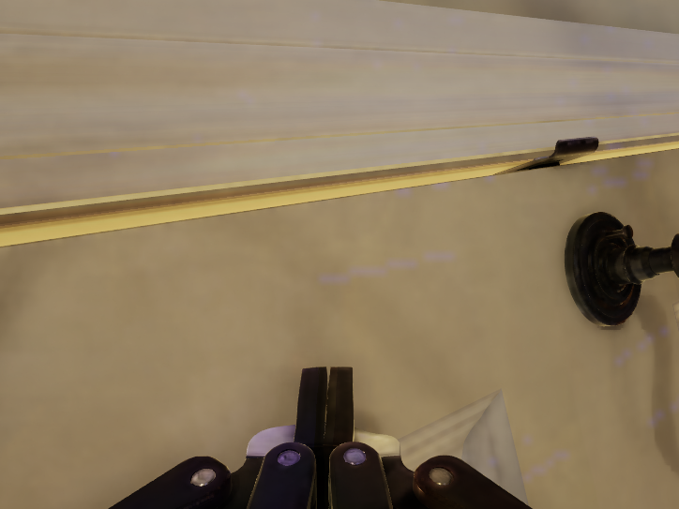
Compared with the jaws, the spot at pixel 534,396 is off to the right.
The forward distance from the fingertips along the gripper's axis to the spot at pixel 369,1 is three inches.
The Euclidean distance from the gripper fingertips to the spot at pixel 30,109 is five inches.
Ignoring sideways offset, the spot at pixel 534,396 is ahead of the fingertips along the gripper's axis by three inches.
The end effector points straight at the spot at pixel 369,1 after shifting one inch to the right and five inches up.
